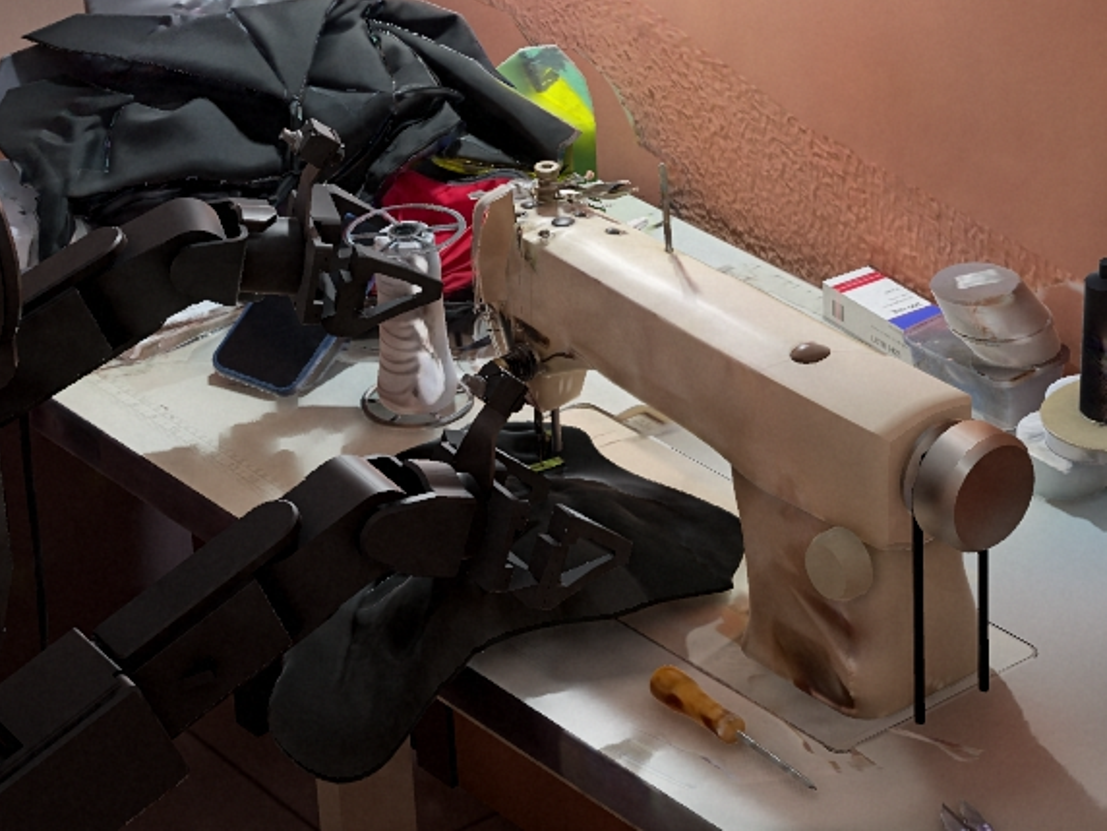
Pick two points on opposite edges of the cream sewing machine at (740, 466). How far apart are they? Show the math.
True size ~ 46.4 cm
Endpoints: (472, 264), (1007, 668)
Apparent size = sqrt((1007 - 472)**2 + (668 - 264)**2) = 670 px
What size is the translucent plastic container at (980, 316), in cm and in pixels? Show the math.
True size ~ 9.7 cm
Endpoints: (949, 267), (1044, 362)
Apparent size = sqrt((1044 - 949)**2 + (362 - 267)**2) = 134 px
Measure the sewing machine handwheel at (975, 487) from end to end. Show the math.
True size ~ 8.5 cm
Endpoints: (907, 453), (1025, 512)
Apparent size = sqrt((1025 - 907)**2 + (512 - 453)**2) = 132 px
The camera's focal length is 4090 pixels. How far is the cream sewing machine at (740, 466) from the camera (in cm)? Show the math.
Distance = focal length * true size / apparent size = 4090 * 46.4 / 670 = 283.2 cm
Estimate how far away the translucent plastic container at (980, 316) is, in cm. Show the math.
Distance = focal length * true size / apparent size = 4090 * 9.7 / 134 = 296.1 cm
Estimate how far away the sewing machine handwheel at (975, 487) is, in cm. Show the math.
Distance = focal length * true size / apparent size = 4090 * 8.5 / 132 = 263.4 cm
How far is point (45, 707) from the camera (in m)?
2.53
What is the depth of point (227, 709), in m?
4.08
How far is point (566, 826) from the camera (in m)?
3.80
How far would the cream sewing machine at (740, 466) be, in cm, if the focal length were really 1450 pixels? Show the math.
Distance = focal length * true size / apparent size = 1450 * 46.4 / 670 = 100.4 cm
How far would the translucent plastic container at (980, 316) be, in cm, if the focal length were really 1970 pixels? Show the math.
Distance = focal length * true size / apparent size = 1970 * 9.7 / 134 = 142.6 cm
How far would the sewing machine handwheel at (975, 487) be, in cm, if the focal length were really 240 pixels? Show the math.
Distance = focal length * true size / apparent size = 240 * 8.5 / 132 = 15.5 cm
